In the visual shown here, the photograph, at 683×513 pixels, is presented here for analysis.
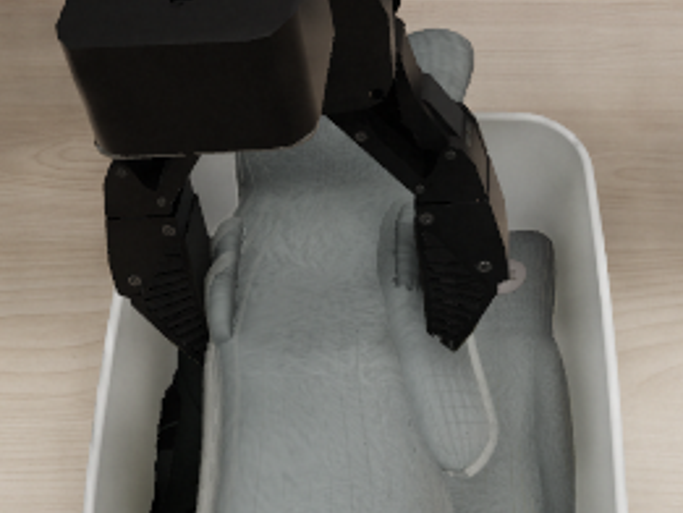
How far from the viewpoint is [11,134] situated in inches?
27.07

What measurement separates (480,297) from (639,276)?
228mm

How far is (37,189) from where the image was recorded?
2.190ft

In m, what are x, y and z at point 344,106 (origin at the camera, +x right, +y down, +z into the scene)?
(0.001, -0.042, 0.358)

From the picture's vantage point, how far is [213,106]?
0.804ft

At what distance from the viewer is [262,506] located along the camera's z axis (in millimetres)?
402

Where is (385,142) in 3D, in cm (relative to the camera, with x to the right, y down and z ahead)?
(1.4, -3.4, 38.4)

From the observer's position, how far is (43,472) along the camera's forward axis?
581mm

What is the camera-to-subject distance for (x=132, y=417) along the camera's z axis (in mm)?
533

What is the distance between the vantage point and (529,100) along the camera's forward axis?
0.690 meters

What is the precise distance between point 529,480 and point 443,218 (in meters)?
0.176

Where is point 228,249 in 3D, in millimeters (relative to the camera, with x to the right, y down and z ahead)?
(-40, -2, 445)

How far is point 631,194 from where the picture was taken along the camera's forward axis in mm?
655

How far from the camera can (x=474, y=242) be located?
40.7cm
